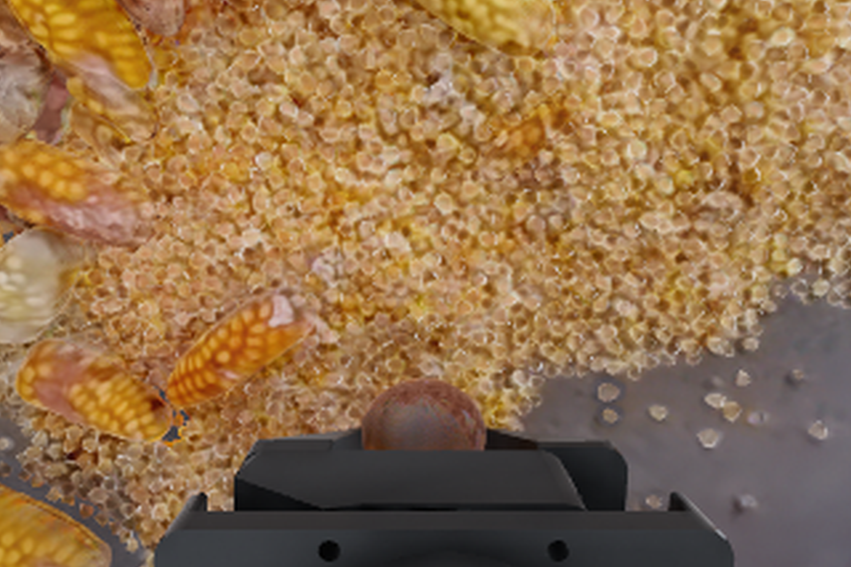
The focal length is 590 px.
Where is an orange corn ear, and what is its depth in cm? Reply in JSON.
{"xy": [200, 368], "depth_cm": 26.4}
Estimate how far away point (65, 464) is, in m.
0.304
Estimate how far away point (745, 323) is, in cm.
28.2
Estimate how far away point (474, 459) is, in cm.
12.7
